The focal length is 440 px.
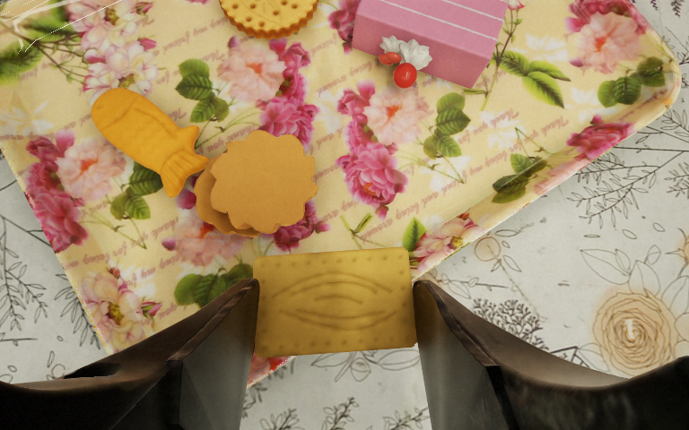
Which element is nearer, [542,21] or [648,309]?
[648,309]

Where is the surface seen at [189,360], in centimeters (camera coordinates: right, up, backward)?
(-3.0, -2.8, -8.5)

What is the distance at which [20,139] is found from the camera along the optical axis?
20.1 centimetres

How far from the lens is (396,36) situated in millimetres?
206

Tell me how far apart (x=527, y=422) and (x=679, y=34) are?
10.52 inches

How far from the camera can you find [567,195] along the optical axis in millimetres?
218

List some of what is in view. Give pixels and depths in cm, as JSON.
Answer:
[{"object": "flower shaped biscuit", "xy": [273, 198], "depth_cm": 18.2}, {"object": "orange toy pastry", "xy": [142, 143], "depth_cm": 19.7}, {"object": "yellow rectangular biscuit", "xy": [349, 317], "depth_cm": 14.5}]

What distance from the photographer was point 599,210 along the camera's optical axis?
8.56 inches

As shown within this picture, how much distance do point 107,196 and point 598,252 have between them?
237 millimetres

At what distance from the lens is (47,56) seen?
0.22 m

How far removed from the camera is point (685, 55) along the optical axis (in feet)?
0.78

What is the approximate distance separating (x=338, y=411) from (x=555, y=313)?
0.11 m

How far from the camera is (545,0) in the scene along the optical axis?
9.39 inches

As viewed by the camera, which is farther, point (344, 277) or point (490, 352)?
point (344, 277)

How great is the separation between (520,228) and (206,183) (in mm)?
150

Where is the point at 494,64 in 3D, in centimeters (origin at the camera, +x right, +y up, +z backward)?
(7.8, 7.9, -22.9)

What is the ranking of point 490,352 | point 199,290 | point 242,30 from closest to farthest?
point 490,352, point 199,290, point 242,30

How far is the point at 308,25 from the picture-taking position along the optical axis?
230mm
